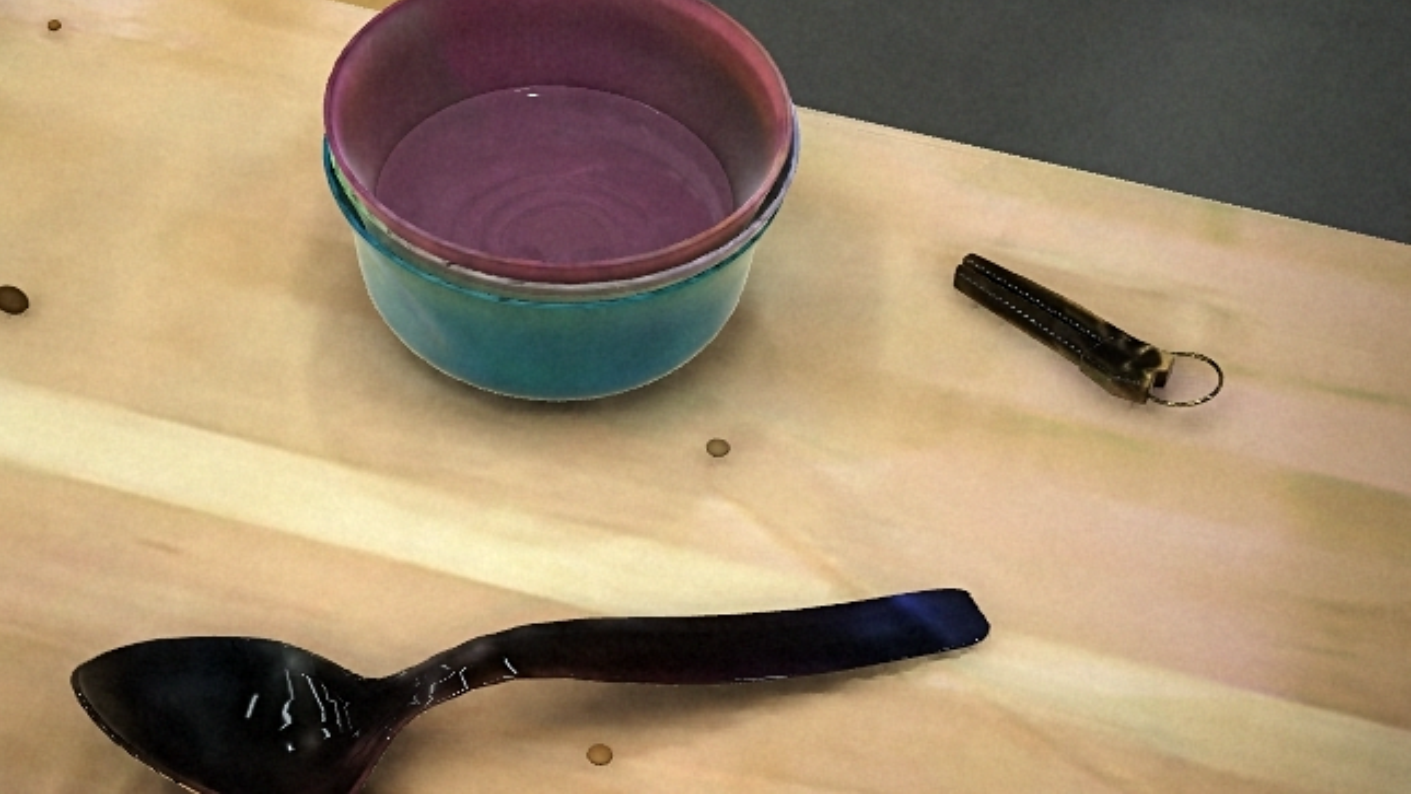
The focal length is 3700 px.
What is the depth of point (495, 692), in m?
0.889
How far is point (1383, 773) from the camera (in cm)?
88.0
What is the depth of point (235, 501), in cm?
93.1
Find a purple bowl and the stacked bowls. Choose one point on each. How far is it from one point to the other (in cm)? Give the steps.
Purple bowl: at (451, 106), depth ≈ 99.7 cm
Stacked bowls: at (397, 246), depth ≈ 92.3 cm
Difference in the image plane ≈ 4.0 cm
Depth difference = 99.7 − 92.3 = 7.4 cm
Straight-line distance = √(difference in the image plane² + depth difference²) = √(4.0² + 7.4²) = 8.4 cm
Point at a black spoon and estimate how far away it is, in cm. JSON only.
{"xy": [298, 714], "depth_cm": 87.6}
